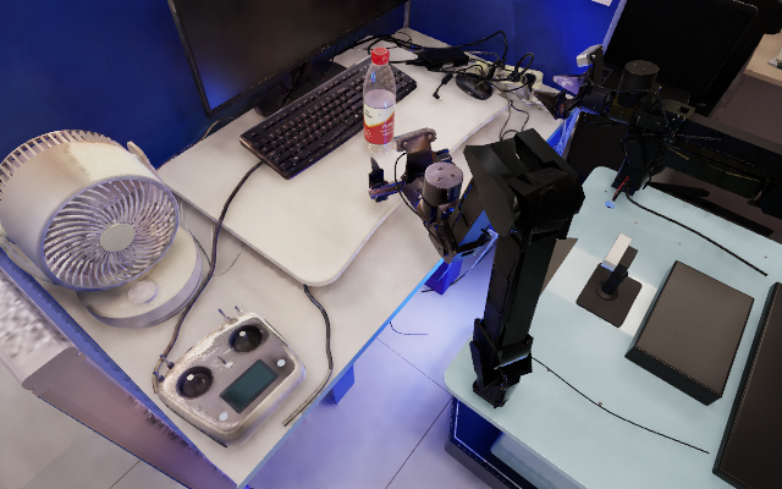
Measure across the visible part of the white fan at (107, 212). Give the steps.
Physical size ≈ 23.3 cm
Opposite edges: (59, 285), (146, 156)
Size in pixels = √((146 - 59)² + (285 - 156)²) = 156 px
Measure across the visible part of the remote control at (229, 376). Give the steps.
Physical size ≈ 16.3 cm
Opposite edges: (196, 343), (269, 416)
Size in pixels = √((269 - 196)² + (416 - 343)²) = 103 px
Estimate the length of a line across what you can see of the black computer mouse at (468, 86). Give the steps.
Physical size ≈ 9.5 cm
Opposite edges: (455, 82), (492, 93)
Size in pixels = √((492 - 455)² + (93 - 82)²) = 39 px
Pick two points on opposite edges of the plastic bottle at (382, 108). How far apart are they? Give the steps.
Physical size ≈ 5.9 cm
Opposite edges: (364, 107), (394, 109)
Size in pixels = √((394 - 364)² + (109 - 107)²) = 30 px
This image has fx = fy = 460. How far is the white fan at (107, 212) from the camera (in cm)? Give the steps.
Distance from the camera = focal length · physical size / size in pixels = 460 · 23.3 / 156 = 68.7 cm
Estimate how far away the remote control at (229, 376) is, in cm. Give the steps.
Distance from the camera = focal length · physical size / size in pixels = 460 · 16.3 / 103 = 72.8 cm
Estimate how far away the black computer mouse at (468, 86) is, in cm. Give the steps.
Distance from the camera = focal length · physical size / size in pixels = 460 · 9.5 / 39 = 112.1 cm
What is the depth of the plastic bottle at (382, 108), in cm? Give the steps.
Distance from the camera = focal length · physical size / size in pixels = 460 · 5.9 / 30 = 90.5 cm
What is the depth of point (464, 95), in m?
1.14
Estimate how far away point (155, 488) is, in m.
1.29
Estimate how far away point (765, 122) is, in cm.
167.0
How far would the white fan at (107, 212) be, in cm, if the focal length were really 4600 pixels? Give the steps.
Distance from the camera = focal length · physical size / size in pixels = 4600 · 23.3 / 156 = 687.1 cm
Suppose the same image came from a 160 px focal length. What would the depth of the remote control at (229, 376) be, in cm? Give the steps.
Distance from the camera = focal length · physical size / size in pixels = 160 · 16.3 / 103 = 25.3 cm
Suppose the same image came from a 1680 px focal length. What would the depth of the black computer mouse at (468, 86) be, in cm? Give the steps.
Distance from the camera = focal length · physical size / size in pixels = 1680 · 9.5 / 39 = 409.2 cm
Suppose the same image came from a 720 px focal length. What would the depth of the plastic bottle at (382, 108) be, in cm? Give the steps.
Distance from the camera = focal length · physical size / size in pixels = 720 · 5.9 / 30 = 141.6 cm
